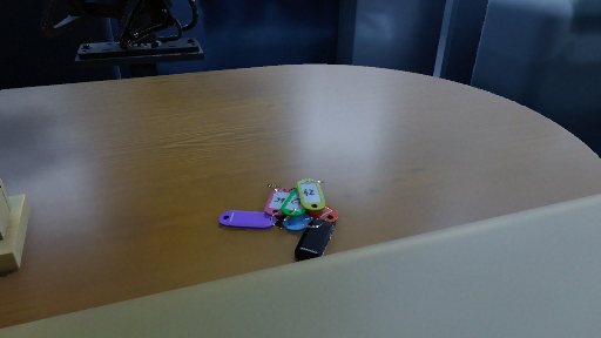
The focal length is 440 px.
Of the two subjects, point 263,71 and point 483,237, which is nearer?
point 483,237

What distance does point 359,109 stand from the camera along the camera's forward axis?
0.612m

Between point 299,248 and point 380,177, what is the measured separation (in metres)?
0.145

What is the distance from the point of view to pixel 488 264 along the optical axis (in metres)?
0.207

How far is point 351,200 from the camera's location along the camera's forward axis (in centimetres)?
41.5

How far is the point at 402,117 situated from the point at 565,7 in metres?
1.080

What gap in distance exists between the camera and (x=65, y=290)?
309mm

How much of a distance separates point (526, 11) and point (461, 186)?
1223mm

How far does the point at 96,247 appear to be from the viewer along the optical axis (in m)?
0.350

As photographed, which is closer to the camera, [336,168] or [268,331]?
[268,331]

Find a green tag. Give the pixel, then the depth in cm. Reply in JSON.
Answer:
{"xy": [289, 211], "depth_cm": 38.0}

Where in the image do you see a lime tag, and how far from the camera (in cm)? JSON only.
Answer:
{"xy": [308, 195], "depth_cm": 39.7}

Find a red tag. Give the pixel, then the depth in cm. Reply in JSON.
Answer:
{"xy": [335, 215], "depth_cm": 38.3}

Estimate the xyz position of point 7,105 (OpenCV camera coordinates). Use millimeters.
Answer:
(-404, -88, 604)

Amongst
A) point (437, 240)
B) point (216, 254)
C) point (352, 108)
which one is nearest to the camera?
point (437, 240)

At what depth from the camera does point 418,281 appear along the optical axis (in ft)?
0.645

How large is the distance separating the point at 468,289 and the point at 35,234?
0.339 meters

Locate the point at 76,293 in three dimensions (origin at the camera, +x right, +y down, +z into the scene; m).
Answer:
(-0.156, 0.087, 0.306)

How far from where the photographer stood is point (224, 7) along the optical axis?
1.974 m

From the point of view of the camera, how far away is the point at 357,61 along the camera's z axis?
2106mm
